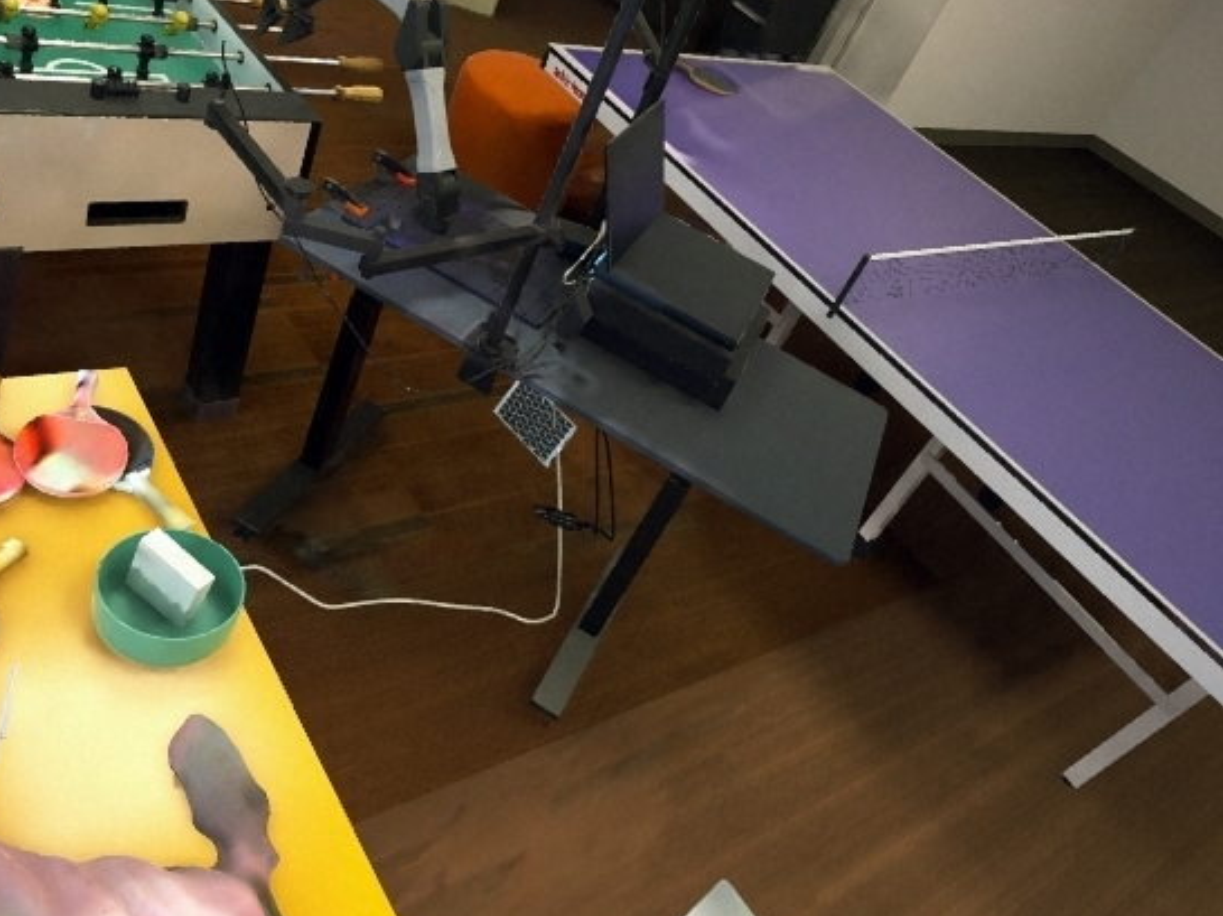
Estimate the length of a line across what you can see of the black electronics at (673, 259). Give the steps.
Actual span ≈ 42.8 cm
Edges: (605, 150), (732, 351)
Span in pixels = √((732 - 605)² + (351 - 150)²) = 238 px
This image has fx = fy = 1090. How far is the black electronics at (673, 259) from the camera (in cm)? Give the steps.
Depth = focal length · actual span / span in pixels = 1090 · 42.8 / 238 = 196.0 cm
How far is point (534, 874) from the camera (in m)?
2.12
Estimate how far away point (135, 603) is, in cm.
134.9
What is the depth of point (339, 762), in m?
2.16
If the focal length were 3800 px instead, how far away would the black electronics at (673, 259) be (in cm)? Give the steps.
Depth = focal length · actual span / span in pixels = 3800 · 42.8 / 238 = 683.4 cm
